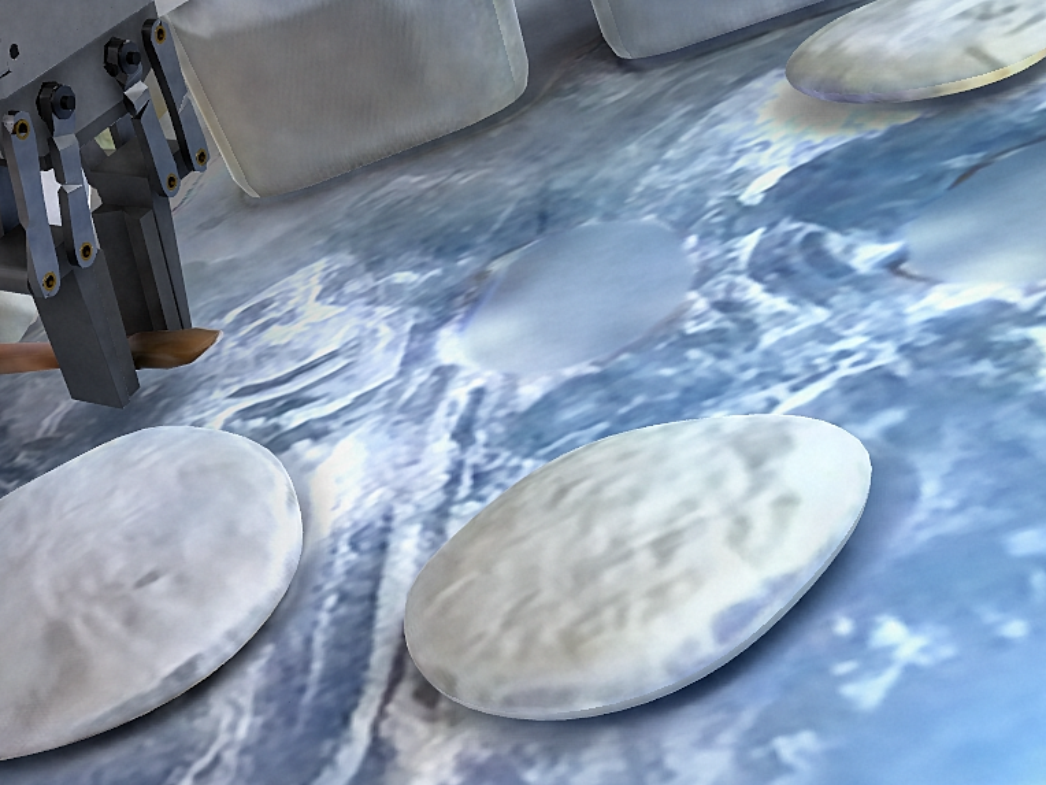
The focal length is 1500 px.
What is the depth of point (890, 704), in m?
0.285
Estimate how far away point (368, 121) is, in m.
0.656
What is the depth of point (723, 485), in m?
0.342
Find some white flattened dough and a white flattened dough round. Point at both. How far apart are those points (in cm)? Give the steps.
White flattened dough: at (596, 600), depth ≈ 32.3 cm
White flattened dough round: at (32, 607), depth ≈ 41.3 cm
Offset across the image ≈ 14.2 cm
Depth offset = 41.3 - 32.3 = 9.0 cm
Straight-line distance = √(offset across the image² + depth offset²) = √(14.2² + 9.0²) = 16.8 cm
